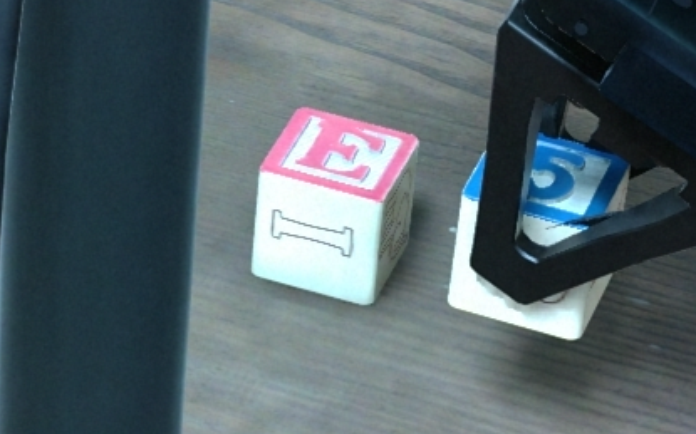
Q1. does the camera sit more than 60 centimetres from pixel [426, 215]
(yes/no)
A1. Yes

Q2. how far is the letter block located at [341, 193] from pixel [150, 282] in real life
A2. Approx. 43.5 centimetres

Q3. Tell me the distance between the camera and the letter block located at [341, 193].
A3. Approx. 96.6 centimetres

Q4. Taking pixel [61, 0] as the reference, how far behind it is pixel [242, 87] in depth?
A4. Approx. 54.4 centimetres

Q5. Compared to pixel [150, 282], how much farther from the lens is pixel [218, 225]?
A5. Approx. 47.2 centimetres

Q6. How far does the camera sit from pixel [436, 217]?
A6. Approx. 101.3 centimetres

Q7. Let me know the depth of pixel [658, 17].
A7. Approx. 82.2 centimetres

